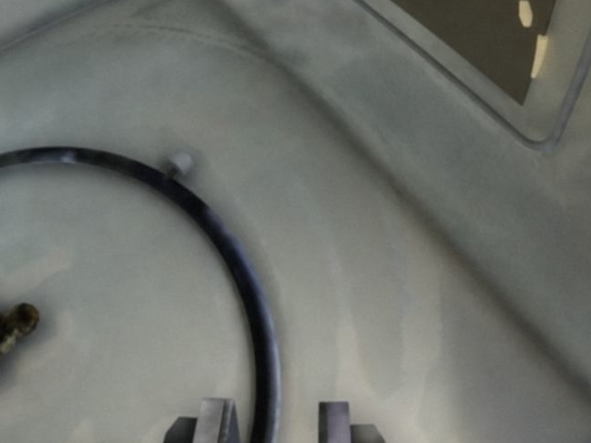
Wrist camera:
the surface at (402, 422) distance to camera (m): 0.152
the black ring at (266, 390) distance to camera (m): 0.154
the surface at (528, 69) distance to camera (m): 0.113
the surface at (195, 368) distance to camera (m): 0.164
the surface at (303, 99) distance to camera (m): 0.220
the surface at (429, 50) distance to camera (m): 0.141
